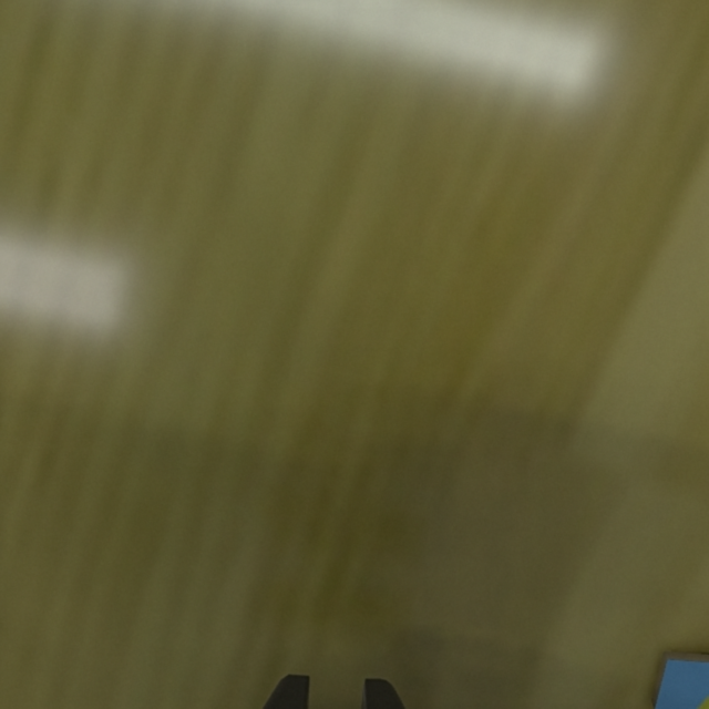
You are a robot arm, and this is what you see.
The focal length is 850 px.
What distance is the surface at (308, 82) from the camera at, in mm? around 110 mm
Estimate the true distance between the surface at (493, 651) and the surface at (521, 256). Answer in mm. around 67 mm
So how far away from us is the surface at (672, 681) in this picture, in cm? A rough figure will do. around 14 cm
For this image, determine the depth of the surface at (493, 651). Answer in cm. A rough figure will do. around 14 cm
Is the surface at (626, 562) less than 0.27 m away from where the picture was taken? yep
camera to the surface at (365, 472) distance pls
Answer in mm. around 129 mm
